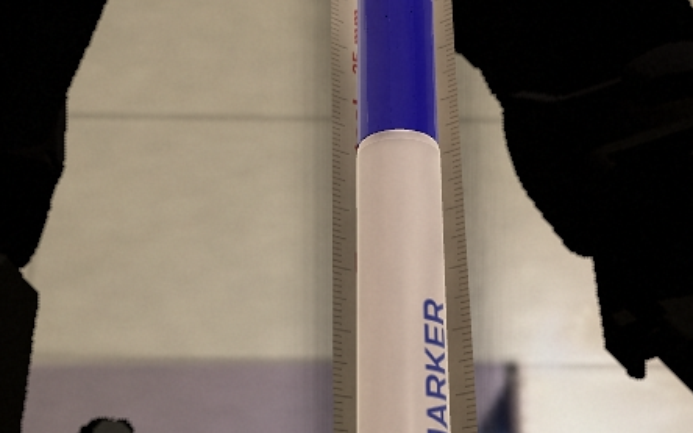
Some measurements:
**What depth does the camera see the point at (389, 193) at, in centimetres? A rough figure will do. Spell it out.**
Twelve centimetres.

**Can you measure the point at (22, 363) to the point at (579, 41), in centimetres? A rough figure will do. Spell it out.**
Eleven centimetres.

**Looking at this photo, what's the depth of the point at (22, 363), in centimetres? A rough figure will do. Spell it out.**
Sixteen centimetres.

**Would you say the point at (113, 399) lies more than 7 centimetres from where the camera is? (yes/no)**
Yes.

**From where this photo was taken, how far away is the point at (579, 41), in centimetres? A rough figure will do. Spell it out.**
Eighteen centimetres.

**Need to know the nearer one: the point at (234, 311) or the point at (425, 11).**
The point at (425, 11).

**What distance is there between the point at (389, 193) and the point at (425, 11), in centimetres? A rough figure will do. Spell it out.**
Three centimetres.

**Give me the direct distance from the point at (381, 224) to the point at (113, 399). Use centimetres. A rough figure will do. Spell it out.**
Six centimetres.

